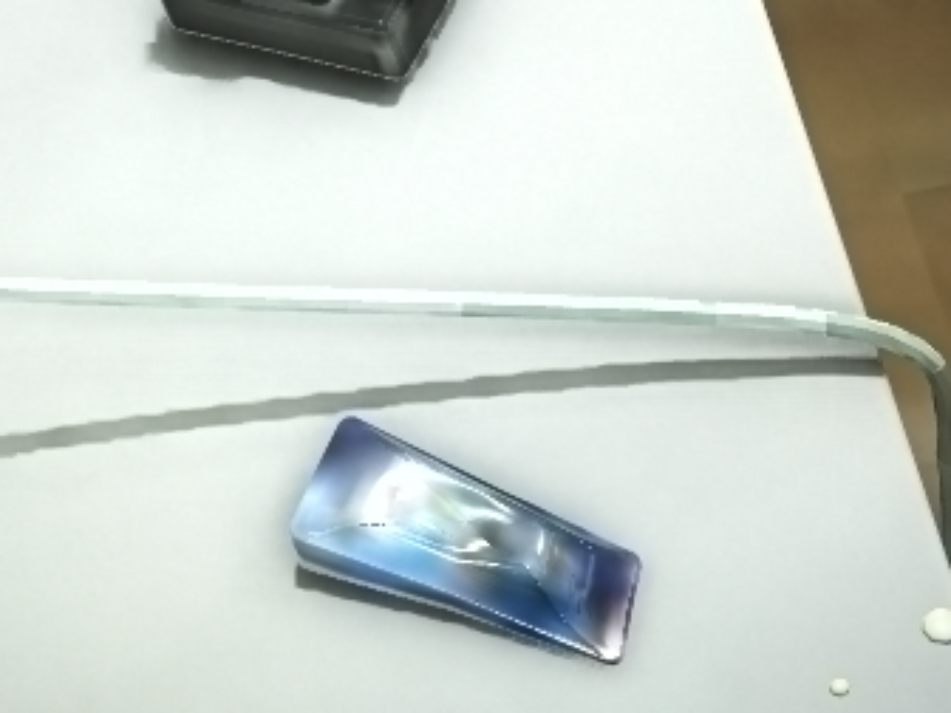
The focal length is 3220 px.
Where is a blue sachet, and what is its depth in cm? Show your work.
Position in the image: (397, 510)
Opposite edges: (308, 482), (627, 637)
Size in pixels = sqrt((627 - 308)^2 + (637 - 482)^2) = 355 px
Actual size: about 10.3 cm
Depth = focal length * actual size / size in pixels = 3220 * 10.3 / 355 = 93.4 cm
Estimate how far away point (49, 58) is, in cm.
107.7
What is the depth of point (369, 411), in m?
0.961
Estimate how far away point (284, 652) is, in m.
0.909
